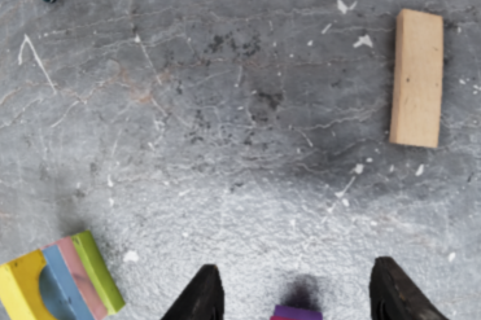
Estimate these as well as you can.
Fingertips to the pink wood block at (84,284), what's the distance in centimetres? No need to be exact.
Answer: Approximately 16 cm.
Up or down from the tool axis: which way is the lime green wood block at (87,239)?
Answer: Down.
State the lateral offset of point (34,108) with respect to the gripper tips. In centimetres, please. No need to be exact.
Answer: Left by 19 cm.
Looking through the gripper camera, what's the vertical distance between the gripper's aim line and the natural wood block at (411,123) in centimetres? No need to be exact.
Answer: Up by 2 cm.
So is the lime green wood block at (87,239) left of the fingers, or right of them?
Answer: Left.
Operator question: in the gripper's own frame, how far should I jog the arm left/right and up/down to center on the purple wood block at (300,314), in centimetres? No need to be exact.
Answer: Right by 1 cm and down by 9 cm.
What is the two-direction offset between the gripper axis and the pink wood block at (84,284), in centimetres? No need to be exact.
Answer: Left by 13 cm and down by 7 cm.
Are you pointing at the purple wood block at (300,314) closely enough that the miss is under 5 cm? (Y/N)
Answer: N.
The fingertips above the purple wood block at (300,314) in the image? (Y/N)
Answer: Y.
